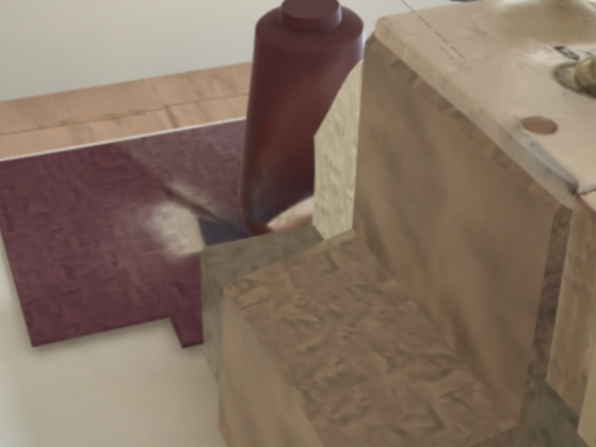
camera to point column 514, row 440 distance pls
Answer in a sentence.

The camera is separated from point column 514, row 440 by 40.2 cm.

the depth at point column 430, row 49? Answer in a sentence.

In camera coordinates, point column 430, row 49 has a depth of 41.2 cm.

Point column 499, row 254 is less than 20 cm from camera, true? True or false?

False

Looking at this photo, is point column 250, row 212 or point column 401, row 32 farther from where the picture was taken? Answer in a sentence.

In terms of distance to the camera, between point column 250, row 212 and point column 401, row 32 the larger belongs to point column 250, row 212.

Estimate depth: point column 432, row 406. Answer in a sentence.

From where the picture was taken, point column 432, row 406 is about 41.2 cm away.

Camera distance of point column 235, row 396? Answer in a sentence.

The distance from the camera to point column 235, row 396 is 49.9 cm.

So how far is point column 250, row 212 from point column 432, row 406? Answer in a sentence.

The vector from point column 250, row 212 to point column 432, row 406 has a length of 25.8 cm.

